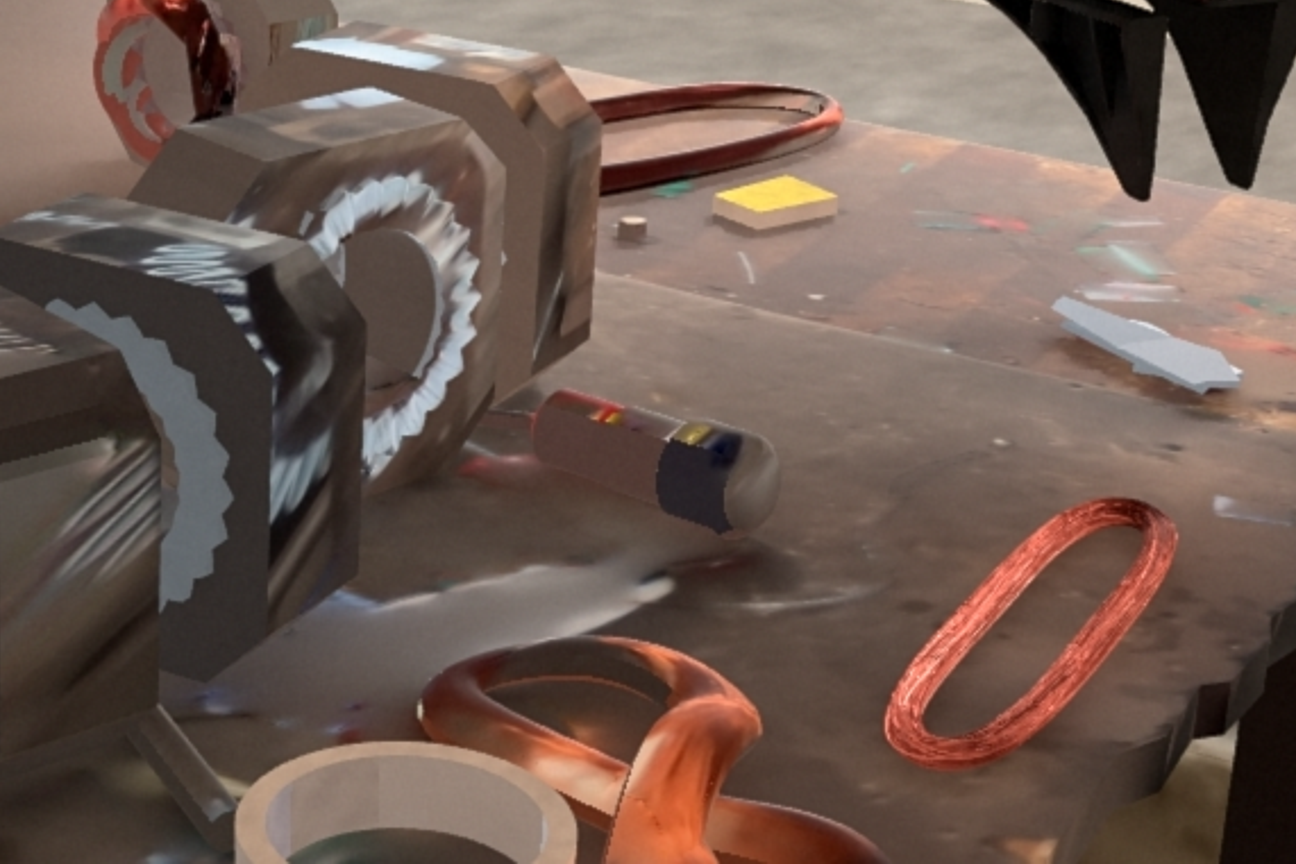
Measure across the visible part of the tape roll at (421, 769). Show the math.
Actual size ≈ 9.1 cm
Edges: (240, 802), (565, 802)
Size in the image = 565 − 240 = 325 px
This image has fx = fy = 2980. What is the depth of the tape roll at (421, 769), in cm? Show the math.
Distance = focal length × actual size / size in the image = 2980 × 9.1 / 325 = 83.4 cm
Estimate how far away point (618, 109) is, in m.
1.56
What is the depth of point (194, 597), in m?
0.94
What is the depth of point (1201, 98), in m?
1.25
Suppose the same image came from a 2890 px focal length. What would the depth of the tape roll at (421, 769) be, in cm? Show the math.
Distance = focal length × actual size / size in the image = 2890 × 9.1 / 325 = 80.9 cm
